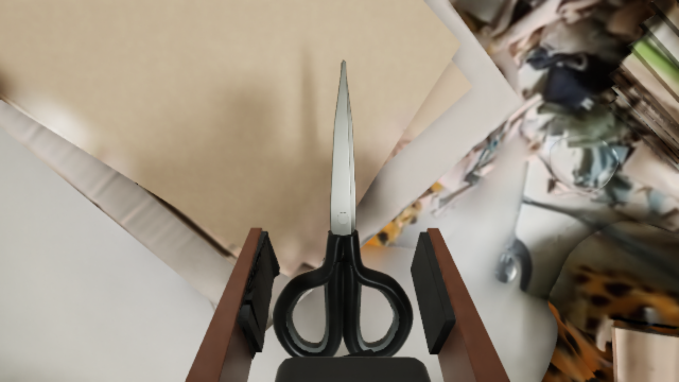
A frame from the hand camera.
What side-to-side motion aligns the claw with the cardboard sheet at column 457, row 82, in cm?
6.8 cm right
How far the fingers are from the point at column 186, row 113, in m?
about 0.121 m
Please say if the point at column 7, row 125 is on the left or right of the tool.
left
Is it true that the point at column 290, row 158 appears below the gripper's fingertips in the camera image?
no
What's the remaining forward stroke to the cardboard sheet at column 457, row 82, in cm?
about 9.5 cm
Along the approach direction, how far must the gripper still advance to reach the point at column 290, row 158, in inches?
about 2.7 in
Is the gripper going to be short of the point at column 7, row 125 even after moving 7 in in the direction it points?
no
